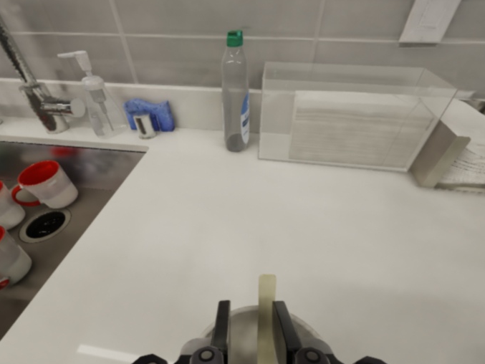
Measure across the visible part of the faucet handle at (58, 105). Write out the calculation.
Physical size ≈ 10.0 cm
Edges: (40, 104), (85, 108)
Size in pixels = sqrt((85 - 40)^2 + (108 - 104)^2) = 45 px
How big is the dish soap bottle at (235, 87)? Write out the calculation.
Physical size ≈ 19.9 cm
Edges: (235, 47), (235, 152)
Size in pixels = 152 - 47 = 105 px
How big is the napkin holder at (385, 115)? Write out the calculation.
Physical size ≈ 30.7 cm
Edges: (260, 111), (439, 121)
Size in pixels = sqrt((439 - 260)^2 + (121 - 111)^2) = 179 px
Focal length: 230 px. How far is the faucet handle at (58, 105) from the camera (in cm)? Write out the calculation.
Depth = focal length * physical size / size in pixels = 230 * 10.0 / 45 = 51.1 cm
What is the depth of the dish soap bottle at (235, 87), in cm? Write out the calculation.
Depth = focal length * physical size / size in pixels = 230 * 19.9 / 105 = 43.6 cm
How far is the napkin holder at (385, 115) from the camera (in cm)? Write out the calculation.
Depth = focal length * physical size / size in pixels = 230 * 30.7 / 179 = 39.4 cm
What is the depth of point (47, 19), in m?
0.486
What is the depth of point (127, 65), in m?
0.527
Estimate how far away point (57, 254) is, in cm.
52.2
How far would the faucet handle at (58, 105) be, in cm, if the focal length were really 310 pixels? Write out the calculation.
Depth = focal length * physical size / size in pixels = 310 * 10.0 / 45 = 68.9 cm
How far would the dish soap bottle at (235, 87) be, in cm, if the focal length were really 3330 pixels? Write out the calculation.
Depth = focal length * physical size / size in pixels = 3330 * 19.9 / 105 = 631.1 cm
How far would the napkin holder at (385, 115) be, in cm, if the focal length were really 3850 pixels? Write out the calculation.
Depth = focal length * physical size / size in pixels = 3850 * 30.7 / 179 = 660.3 cm
